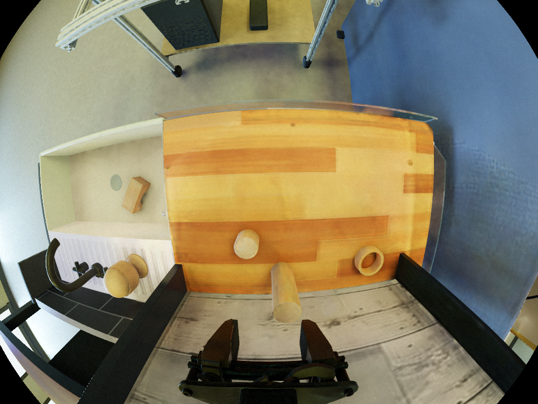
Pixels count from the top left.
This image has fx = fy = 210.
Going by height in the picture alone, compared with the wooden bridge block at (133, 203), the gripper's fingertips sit lower.
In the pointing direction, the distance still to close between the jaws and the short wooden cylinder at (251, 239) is 95 millimeters.
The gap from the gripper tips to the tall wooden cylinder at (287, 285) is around 73 millimeters.
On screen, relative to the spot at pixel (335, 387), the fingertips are higher.
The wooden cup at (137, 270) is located 225 millimeters from the end effector's fingertips.
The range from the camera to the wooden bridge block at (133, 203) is 321 millimeters.
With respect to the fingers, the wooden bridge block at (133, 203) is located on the left.
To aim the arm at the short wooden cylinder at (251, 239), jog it 20 millimeters left and 56 millimeters up.
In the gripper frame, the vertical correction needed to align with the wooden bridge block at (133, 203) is 90 millimeters up.
